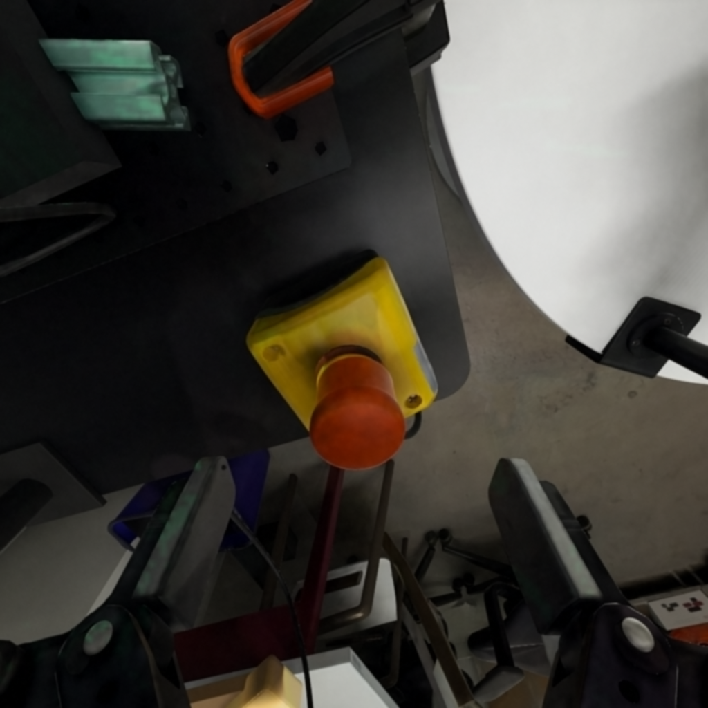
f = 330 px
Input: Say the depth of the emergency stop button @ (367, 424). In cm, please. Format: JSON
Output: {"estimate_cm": 11.7}
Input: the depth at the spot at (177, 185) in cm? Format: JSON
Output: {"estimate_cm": 16.3}
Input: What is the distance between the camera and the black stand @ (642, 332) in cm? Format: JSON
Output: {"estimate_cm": 36.1}
